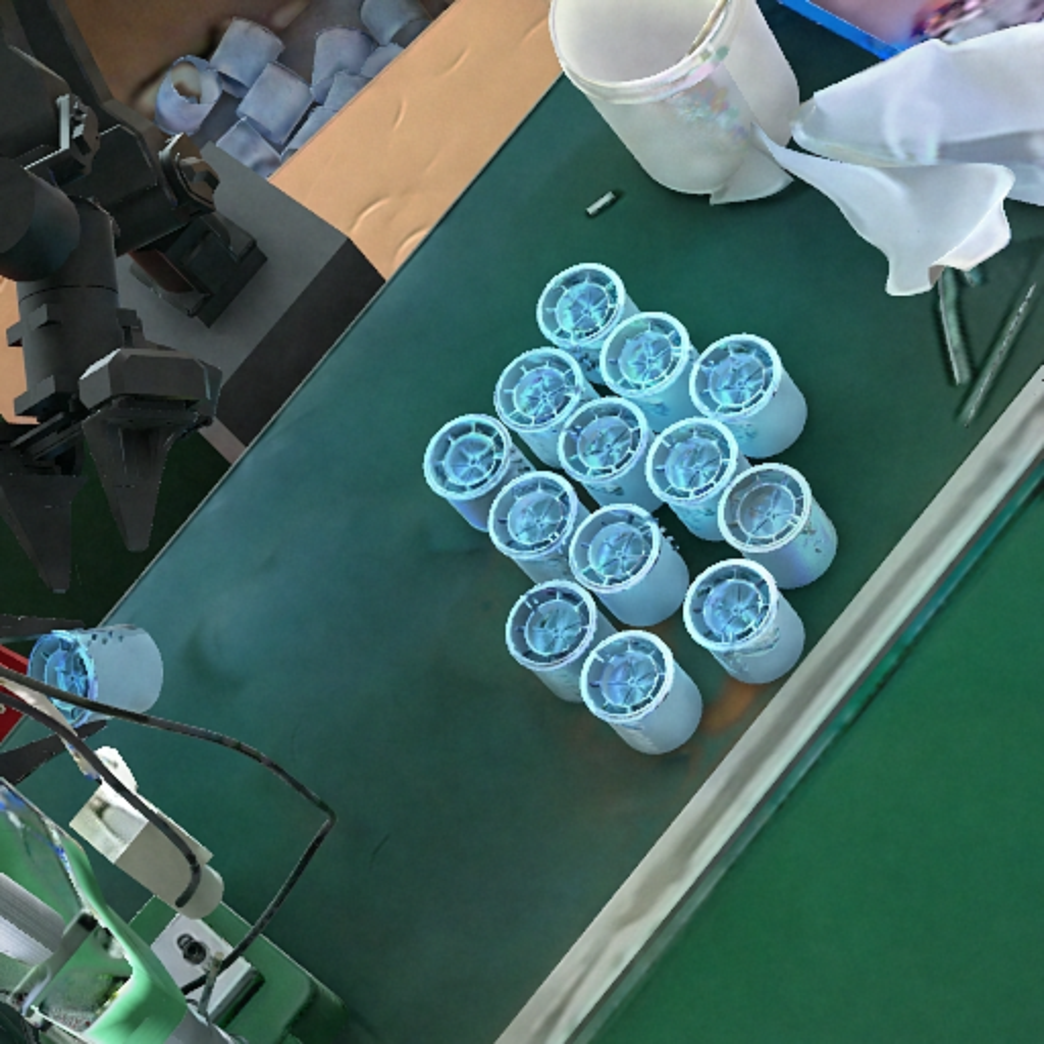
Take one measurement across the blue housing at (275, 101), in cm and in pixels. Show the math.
Actual size ≈ 4.9 cm
Endpoints: (253, 87), (299, 118)
Size in the image = √((299 - 253)² + (118 - 87)²) = 55 px
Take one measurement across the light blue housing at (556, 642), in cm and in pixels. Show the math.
Actual size ≈ 5.2 cm
Endpoints: (532, 670), (593, 601)
Size in the image = √((593 - 532)² + (670 - 601)²) = 92 px
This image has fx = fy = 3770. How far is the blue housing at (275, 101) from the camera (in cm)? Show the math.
Distance = focal length · actual size / size in the image = 3770 · 4.9 / 55 = 335.9 cm
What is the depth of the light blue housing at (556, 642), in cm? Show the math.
Distance = focal length · actual size / size in the image = 3770 · 5.2 / 92 = 213.1 cm
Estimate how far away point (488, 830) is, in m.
2.147
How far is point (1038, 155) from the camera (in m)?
2.172
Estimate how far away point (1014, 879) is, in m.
2.011
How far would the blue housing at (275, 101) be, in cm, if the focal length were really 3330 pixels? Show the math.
Distance = focal length · actual size / size in the image = 3330 · 4.9 / 55 = 296.7 cm
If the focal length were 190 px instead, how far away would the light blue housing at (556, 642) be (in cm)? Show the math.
Distance = focal length · actual size / size in the image = 190 · 5.2 / 92 = 10.7 cm
